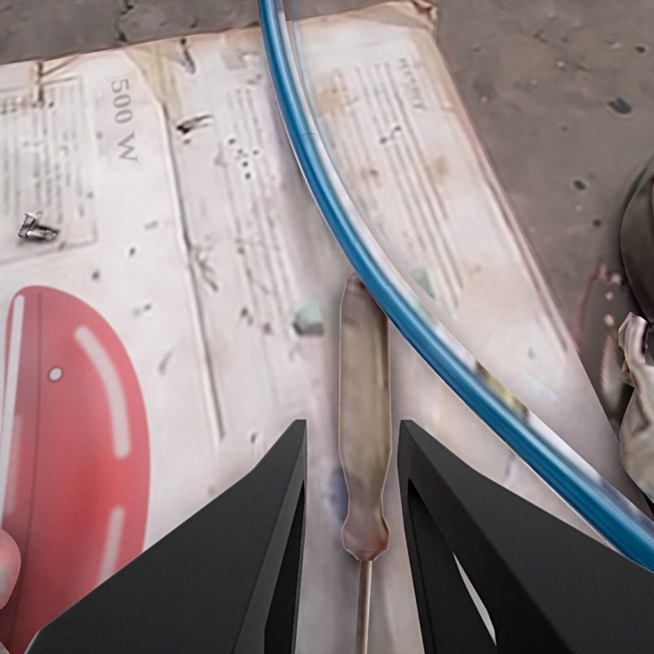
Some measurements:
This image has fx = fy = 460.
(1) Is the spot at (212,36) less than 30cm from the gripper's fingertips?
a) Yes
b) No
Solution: a
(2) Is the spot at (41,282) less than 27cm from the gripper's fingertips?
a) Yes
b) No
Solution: a
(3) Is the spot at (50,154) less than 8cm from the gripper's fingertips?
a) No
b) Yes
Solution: a
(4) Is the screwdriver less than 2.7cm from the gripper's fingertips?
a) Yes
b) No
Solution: a
